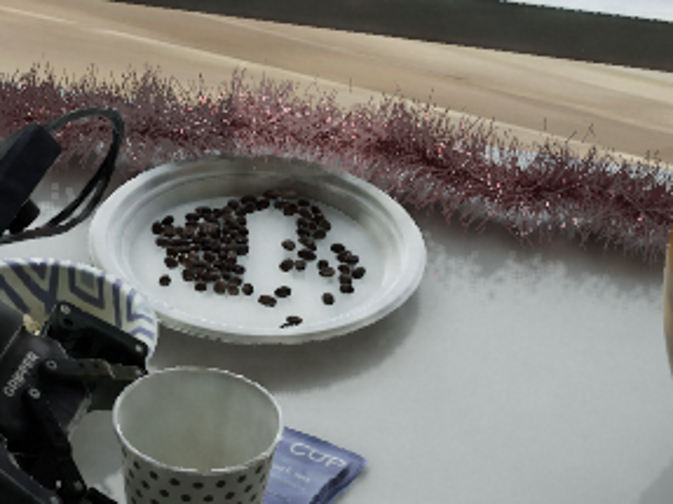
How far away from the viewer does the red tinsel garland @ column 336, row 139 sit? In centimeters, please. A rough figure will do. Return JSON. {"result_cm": 150}
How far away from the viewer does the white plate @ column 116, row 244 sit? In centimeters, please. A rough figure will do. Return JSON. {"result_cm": 142}
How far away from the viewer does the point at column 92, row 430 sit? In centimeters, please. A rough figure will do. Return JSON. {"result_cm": 129}
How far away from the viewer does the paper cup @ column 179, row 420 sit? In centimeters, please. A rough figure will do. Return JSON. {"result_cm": 117}
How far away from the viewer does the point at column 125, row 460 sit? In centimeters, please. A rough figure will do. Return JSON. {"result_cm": 111}
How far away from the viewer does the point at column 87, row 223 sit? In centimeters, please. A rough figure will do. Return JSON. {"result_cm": 147}
